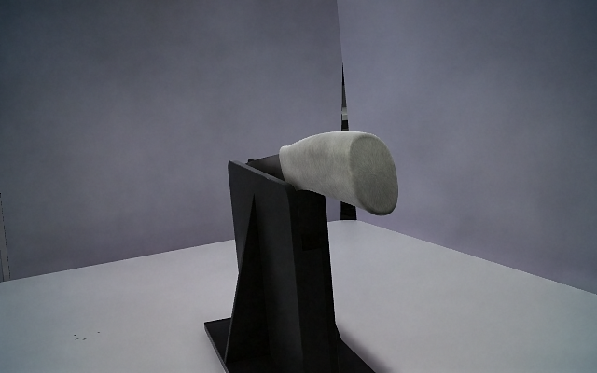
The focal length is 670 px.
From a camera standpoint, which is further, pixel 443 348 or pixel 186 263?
pixel 186 263

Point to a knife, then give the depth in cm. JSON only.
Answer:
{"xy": [329, 170], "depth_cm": 26.8}

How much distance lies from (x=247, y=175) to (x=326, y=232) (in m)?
0.096

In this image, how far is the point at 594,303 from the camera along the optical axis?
1.583ft

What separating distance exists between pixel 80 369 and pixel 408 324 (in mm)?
225

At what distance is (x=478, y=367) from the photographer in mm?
396

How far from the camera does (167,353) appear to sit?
1.499 feet

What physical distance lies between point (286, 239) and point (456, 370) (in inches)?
5.37

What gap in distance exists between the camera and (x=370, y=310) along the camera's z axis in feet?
1.660

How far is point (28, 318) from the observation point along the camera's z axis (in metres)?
0.557

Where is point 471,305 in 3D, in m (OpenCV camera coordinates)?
(0.129, 0.089, 0.500)

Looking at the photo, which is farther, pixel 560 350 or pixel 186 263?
pixel 186 263

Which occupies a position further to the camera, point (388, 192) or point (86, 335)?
point (86, 335)

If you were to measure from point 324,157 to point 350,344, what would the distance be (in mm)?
210

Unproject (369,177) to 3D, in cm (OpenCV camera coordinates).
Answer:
(2.6, -0.3, 24.7)

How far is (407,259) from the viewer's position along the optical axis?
0.635 m

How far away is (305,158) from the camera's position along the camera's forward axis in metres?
0.300

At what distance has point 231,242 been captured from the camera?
0.762m
